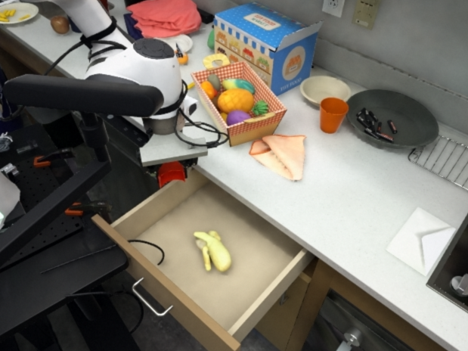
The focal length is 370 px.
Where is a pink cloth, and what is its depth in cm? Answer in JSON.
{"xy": [162, 13], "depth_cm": 143.1}
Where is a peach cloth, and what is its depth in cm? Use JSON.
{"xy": [281, 162], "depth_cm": 99.0}
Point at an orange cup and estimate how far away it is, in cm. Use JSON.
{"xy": [330, 109], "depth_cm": 108.9}
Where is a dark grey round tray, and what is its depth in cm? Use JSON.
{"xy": [401, 107], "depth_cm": 116.1}
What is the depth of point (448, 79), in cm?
105.8
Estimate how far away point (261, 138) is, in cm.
105.9
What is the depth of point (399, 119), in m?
1.132
